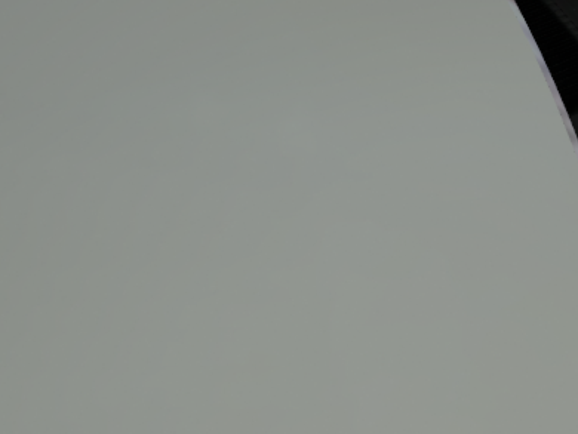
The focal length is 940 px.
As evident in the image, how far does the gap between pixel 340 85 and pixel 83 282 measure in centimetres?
8.8

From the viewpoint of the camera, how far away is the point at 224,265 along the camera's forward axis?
230 millimetres

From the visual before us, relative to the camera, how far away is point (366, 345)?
21.8 centimetres

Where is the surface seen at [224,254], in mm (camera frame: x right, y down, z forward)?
(-16, 9, 232)

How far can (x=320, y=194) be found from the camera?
24.0 centimetres

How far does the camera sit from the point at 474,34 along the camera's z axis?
0.268 meters

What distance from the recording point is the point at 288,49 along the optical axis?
267mm

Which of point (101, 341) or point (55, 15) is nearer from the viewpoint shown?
point (101, 341)

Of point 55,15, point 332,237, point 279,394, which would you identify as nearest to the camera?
point 279,394

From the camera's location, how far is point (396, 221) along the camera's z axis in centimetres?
23.5

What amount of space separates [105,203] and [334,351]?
0.233ft

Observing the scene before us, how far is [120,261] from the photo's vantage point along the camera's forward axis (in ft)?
0.761

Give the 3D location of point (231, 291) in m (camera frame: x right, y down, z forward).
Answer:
(-0.014, 0.018, 0.226)

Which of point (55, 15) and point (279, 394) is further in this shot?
point (55, 15)

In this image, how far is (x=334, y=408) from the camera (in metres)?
0.210

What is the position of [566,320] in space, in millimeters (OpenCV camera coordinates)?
(65, 24, 219)

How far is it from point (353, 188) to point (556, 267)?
0.054 meters

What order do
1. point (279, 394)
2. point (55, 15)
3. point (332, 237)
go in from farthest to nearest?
point (55, 15), point (332, 237), point (279, 394)

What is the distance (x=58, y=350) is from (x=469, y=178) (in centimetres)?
11.0

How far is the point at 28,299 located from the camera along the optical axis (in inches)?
8.93

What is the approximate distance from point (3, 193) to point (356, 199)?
91 millimetres

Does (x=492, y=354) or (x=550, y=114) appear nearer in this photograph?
(x=492, y=354)

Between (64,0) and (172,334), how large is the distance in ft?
0.384
